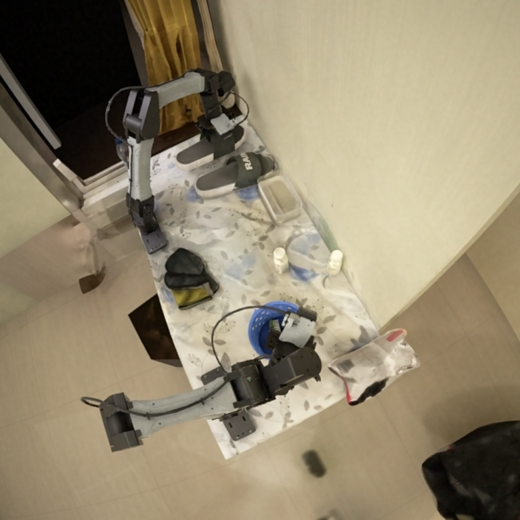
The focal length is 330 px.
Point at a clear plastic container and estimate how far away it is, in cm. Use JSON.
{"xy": [283, 196], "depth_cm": 103.7}
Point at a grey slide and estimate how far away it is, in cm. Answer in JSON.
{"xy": [208, 185], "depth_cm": 106.5}
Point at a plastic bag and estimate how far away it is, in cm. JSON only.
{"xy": [364, 367], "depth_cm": 76.9}
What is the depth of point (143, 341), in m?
1.303
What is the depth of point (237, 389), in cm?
53.7
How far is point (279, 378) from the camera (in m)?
0.545
